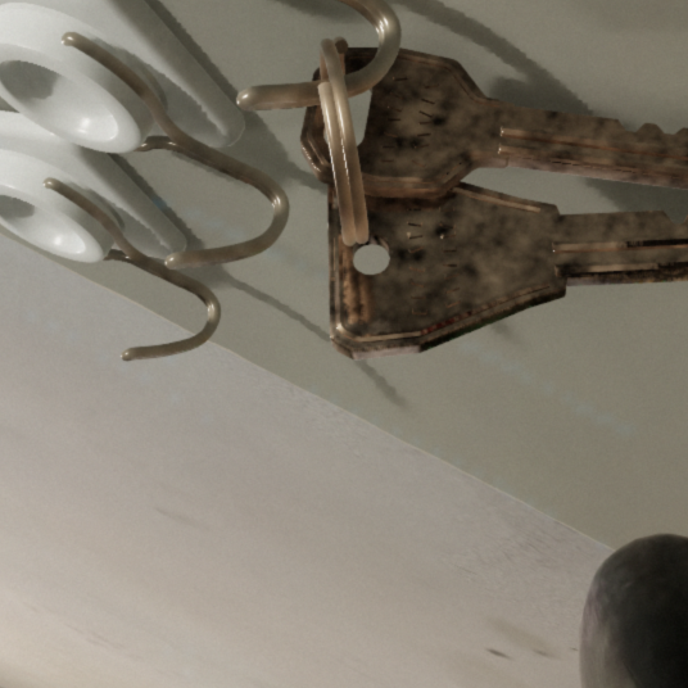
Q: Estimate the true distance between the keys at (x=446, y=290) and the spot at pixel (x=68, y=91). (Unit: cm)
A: 8.8 cm
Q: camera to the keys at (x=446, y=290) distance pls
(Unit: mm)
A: 164 mm
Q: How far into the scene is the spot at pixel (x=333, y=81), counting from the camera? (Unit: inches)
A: 6.1 in
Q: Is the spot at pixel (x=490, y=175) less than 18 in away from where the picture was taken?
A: Yes
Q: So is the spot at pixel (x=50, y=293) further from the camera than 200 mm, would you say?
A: Yes
